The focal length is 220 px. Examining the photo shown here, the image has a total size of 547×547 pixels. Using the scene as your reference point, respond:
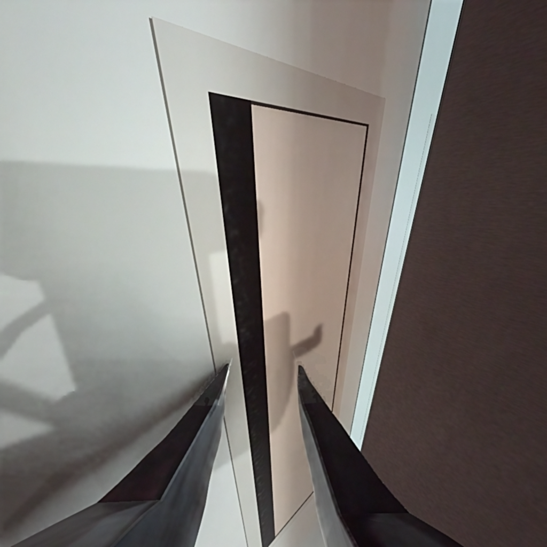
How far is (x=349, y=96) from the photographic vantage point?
10.5 cm

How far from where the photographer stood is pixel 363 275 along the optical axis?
170 millimetres

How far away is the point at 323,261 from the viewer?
0.134 metres

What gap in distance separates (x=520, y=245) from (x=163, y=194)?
0.555 feet

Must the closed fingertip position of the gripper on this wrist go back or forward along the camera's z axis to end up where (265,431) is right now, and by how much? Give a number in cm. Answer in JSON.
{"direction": "forward", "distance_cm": 4.3}

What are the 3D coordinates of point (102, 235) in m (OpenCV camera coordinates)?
(-0.050, -0.011, 0.063)

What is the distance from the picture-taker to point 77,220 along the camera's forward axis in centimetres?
5.9

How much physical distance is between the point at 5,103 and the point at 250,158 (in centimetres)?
6.1

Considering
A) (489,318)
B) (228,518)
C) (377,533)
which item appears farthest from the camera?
(228,518)

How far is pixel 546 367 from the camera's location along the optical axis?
11.7 centimetres

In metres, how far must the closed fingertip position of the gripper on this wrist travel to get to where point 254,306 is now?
0.032

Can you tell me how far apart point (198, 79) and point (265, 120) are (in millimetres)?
26

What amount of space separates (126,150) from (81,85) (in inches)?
0.58

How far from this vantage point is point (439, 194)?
13.3 centimetres

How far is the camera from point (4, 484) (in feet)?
0.220

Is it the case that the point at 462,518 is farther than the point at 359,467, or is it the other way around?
the point at 462,518

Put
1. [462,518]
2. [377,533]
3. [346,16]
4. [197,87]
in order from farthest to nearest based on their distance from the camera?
[462,518]
[346,16]
[197,87]
[377,533]

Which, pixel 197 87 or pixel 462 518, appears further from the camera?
pixel 462 518

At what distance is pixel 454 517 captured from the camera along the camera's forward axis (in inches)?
7.27

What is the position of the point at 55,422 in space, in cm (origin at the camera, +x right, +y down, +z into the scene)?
(-7.1, 4.8, 7.1)

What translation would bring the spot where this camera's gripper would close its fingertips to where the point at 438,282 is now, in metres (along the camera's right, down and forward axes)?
(0.117, -0.042, 0.039)

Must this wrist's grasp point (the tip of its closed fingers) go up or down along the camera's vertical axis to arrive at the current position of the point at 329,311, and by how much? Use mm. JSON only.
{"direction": "up", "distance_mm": 21}

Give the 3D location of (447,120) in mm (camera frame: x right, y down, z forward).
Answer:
(97, -86, 122)

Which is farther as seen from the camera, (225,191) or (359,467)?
(225,191)

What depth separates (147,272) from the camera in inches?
2.90

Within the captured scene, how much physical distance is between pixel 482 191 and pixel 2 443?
0.727ft

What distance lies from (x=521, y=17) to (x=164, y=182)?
0.545 feet
